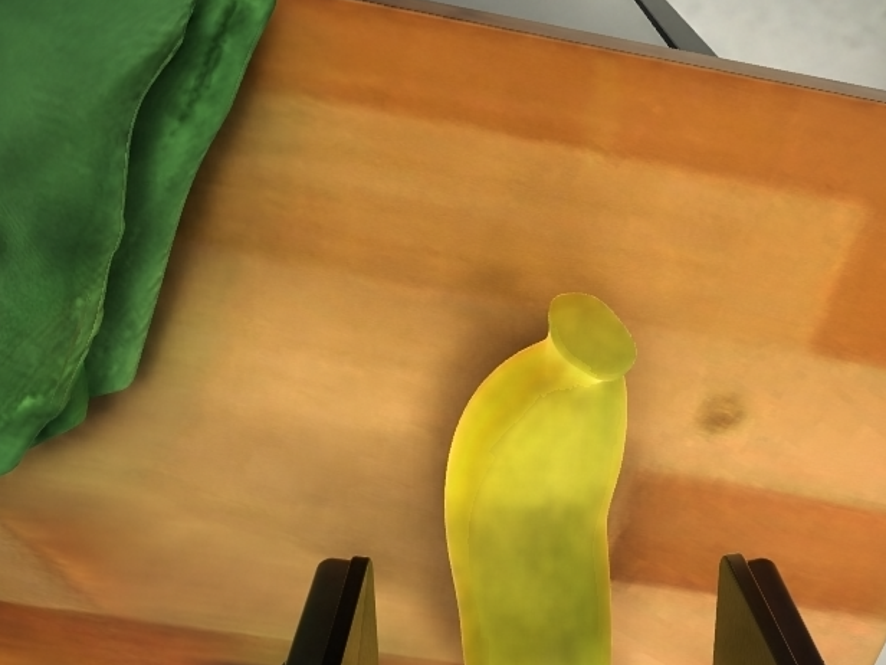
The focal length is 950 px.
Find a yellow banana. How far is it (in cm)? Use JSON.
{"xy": [519, 428], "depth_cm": 14.8}
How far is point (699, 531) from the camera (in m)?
0.194
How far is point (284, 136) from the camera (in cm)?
15.6
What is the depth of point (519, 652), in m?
0.167
